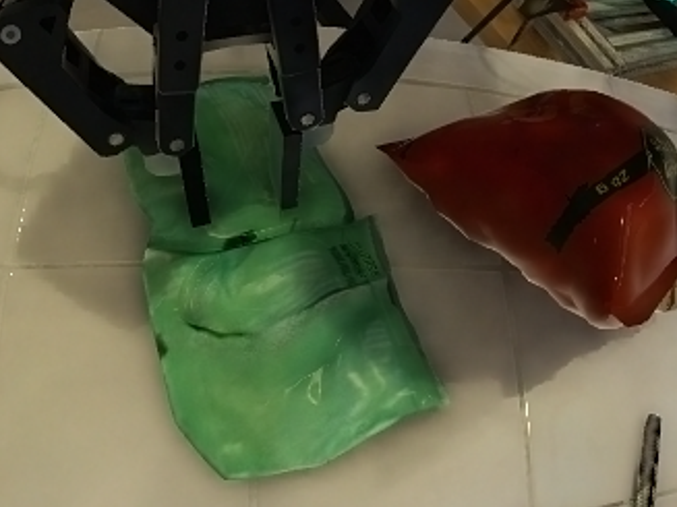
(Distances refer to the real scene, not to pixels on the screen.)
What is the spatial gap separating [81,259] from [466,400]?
0.557ft

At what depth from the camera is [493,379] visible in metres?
0.20

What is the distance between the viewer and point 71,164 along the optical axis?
217mm

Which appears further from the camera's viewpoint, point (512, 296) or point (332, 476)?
point (512, 296)

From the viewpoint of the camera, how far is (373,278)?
0.21 meters

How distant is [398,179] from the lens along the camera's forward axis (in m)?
0.24

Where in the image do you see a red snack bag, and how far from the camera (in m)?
(553,160), 0.168 m

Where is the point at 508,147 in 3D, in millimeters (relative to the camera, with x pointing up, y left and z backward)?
(40, -61, -181)

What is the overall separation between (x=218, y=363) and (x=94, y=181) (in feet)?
0.34

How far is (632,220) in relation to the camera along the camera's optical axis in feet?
0.48

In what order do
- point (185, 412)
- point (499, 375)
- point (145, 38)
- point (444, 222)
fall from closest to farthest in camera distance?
1. point (185, 412)
2. point (499, 375)
3. point (444, 222)
4. point (145, 38)

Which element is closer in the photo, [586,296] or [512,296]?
[586,296]

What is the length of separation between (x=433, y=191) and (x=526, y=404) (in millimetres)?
97

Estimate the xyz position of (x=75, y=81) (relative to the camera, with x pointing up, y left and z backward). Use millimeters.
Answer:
(49, 71, -125)

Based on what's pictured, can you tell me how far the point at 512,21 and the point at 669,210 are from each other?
1.349ft

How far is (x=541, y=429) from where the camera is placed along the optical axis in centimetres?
19.8

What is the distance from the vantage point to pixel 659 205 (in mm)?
157

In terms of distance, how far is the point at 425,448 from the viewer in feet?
0.62
